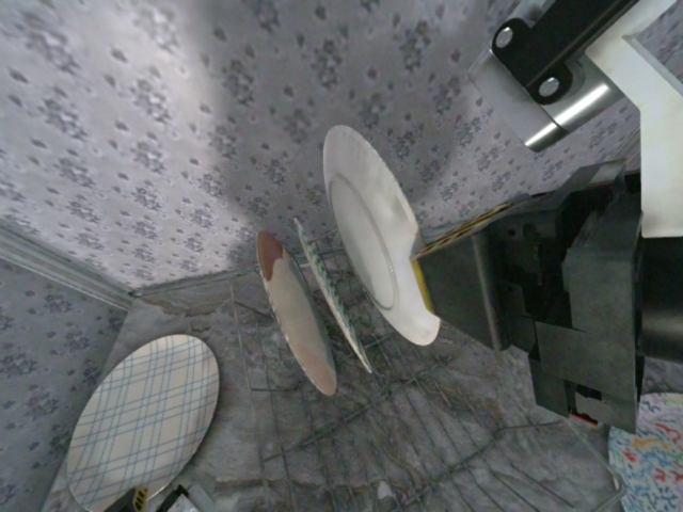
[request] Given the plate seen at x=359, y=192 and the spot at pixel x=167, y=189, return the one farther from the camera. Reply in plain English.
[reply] The spot at pixel x=167, y=189 is the more distant one.
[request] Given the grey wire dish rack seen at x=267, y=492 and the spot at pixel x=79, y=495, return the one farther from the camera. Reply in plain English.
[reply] The spot at pixel x=79, y=495 is the more distant one.
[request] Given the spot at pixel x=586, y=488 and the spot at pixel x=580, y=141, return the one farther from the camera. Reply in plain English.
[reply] The spot at pixel x=580, y=141 is the more distant one.
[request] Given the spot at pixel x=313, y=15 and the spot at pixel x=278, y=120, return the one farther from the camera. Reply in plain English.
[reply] The spot at pixel x=278, y=120 is the more distant one.
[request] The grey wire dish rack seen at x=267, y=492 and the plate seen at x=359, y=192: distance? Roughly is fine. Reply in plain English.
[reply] I'd say 33 cm.
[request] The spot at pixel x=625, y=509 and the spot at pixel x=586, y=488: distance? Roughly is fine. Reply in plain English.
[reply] Around 3 cm.
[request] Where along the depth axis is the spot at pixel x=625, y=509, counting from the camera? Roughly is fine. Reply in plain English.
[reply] 26 cm, roughly.
